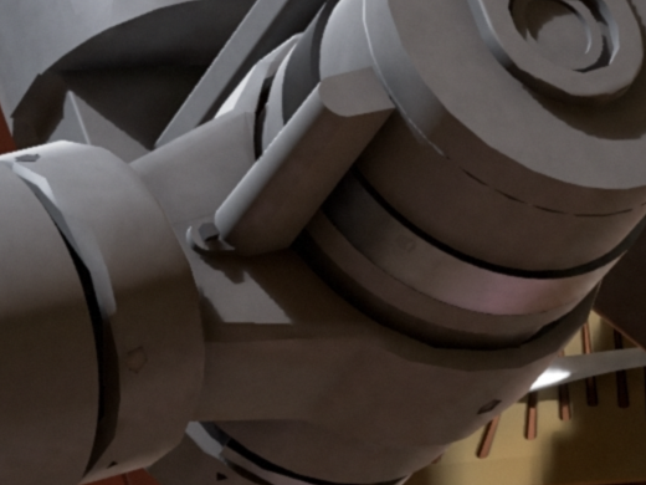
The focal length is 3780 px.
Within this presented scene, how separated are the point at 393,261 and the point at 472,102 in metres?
0.040

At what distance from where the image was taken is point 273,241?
0.742 m

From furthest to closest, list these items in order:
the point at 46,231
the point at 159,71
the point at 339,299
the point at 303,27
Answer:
the point at 159,71, the point at 303,27, the point at 339,299, the point at 46,231

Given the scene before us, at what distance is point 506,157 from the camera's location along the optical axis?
0.709 metres

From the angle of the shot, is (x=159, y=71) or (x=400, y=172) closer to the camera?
(x=400, y=172)

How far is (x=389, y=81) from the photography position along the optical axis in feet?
2.355

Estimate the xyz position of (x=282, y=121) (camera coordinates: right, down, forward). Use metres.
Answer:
(-0.008, -0.024, 0.748)

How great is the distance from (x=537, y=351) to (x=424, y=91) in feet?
0.253

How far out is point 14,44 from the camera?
0.844 m

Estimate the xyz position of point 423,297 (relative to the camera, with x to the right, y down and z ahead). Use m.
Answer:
(0.020, 0.011, 0.740)

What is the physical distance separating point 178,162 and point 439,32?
63 millimetres

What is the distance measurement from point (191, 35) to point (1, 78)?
0.146ft

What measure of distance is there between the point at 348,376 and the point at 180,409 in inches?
1.84

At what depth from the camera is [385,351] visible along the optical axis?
2.454ft

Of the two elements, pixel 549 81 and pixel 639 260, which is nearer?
pixel 549 81

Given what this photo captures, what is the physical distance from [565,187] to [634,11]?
51mm

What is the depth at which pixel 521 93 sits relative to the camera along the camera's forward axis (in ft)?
2.361

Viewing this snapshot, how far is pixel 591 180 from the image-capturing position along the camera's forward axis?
2.347 ft

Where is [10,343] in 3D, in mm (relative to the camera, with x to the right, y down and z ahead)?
(-57, 18, 686)

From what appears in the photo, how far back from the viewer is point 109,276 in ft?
2.316

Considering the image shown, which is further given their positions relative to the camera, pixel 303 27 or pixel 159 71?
pixel 159 71

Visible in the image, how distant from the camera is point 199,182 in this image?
0.747m

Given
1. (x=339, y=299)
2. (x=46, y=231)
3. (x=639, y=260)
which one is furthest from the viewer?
(x=639, y=260)
